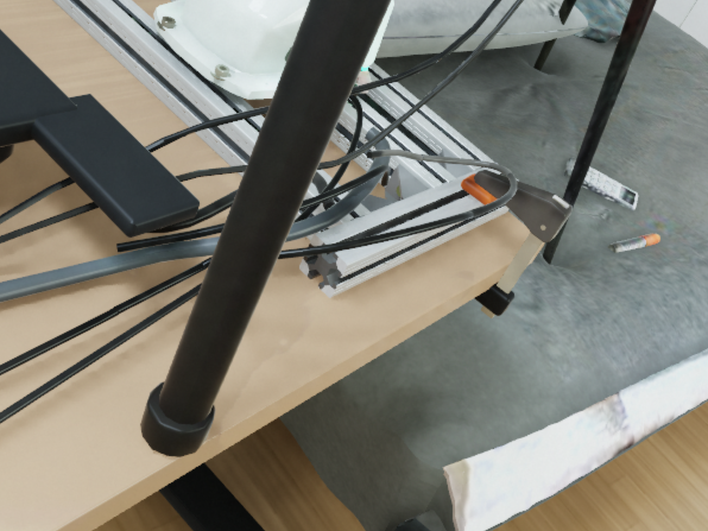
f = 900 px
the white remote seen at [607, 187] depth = 1.6 m
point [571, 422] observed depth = 1.2 m
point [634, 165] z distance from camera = 1.7 m
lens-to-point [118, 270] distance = 0.6 m
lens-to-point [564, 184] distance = 1.5 m
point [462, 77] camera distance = 1.7 m
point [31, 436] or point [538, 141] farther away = point [538, 141]
